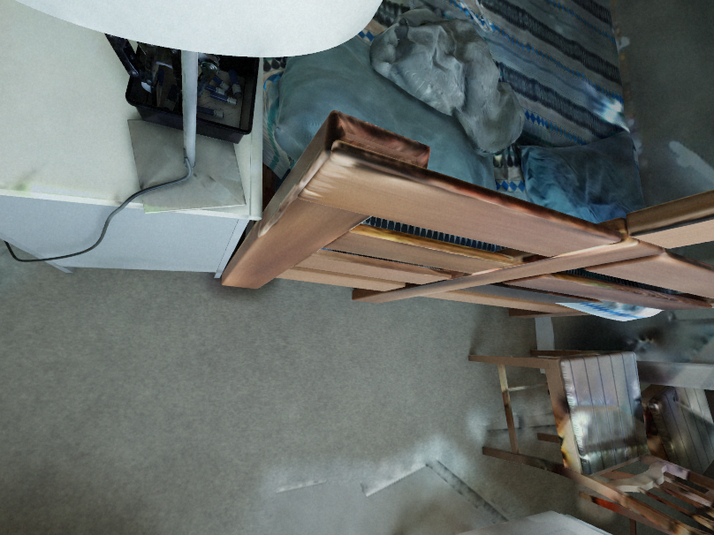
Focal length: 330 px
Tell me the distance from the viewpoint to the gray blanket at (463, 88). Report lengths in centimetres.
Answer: 81.8 cm
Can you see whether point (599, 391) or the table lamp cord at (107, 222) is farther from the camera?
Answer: point (599, 391)
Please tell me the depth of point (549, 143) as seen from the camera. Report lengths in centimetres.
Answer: 118.9 cm
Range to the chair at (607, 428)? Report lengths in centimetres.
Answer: 127.6 cm
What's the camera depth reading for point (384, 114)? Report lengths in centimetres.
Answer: 69.4 cm
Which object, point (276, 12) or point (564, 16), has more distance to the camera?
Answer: point (564, 16)
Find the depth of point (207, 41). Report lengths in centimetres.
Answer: 18.1 cm
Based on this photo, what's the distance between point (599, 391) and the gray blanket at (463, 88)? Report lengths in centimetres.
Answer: 120.7 cm
